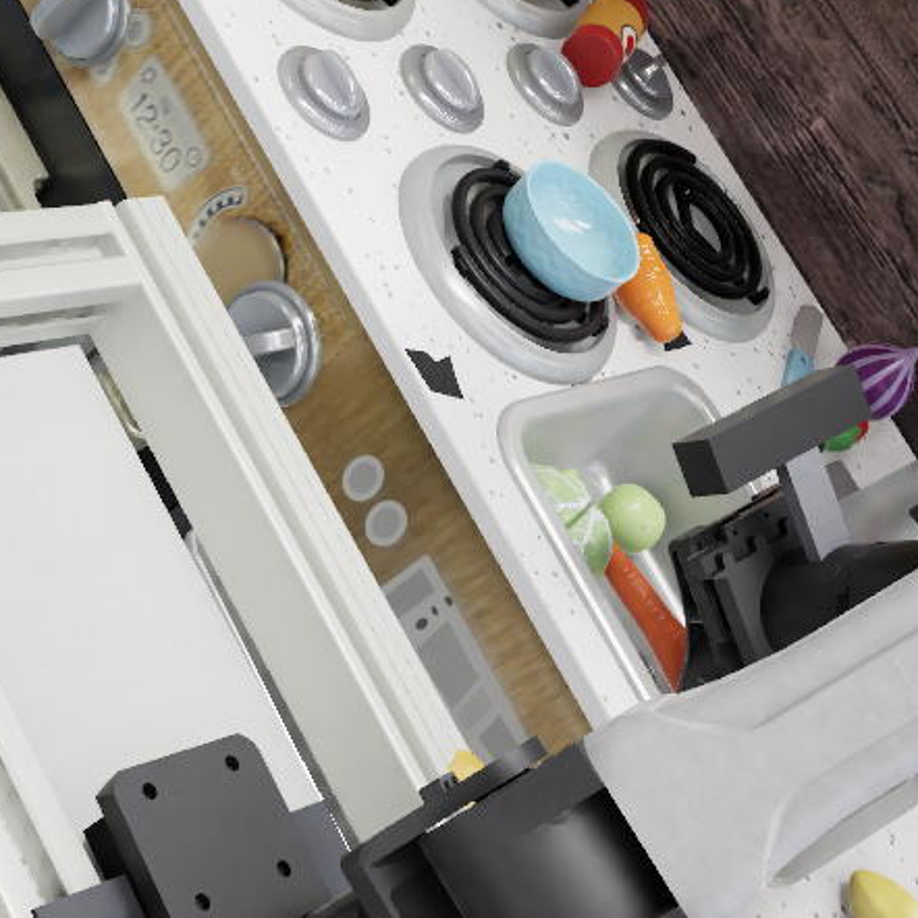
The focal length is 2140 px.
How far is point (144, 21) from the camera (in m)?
1.044
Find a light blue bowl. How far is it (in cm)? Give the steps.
Position in the image: (543, 221)
Opposite edges: (517, 180), (620, 284)
Span in the image = sqrt((620 - 517)**2 + (284 - 180)**2) = 146 px
Actual span ~ 7.1 cm
Distance = focal length * actual span / span in the image = 2140 * 7.1 / 146 = 104.1 cm
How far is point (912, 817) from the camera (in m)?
1.036
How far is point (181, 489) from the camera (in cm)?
86.9
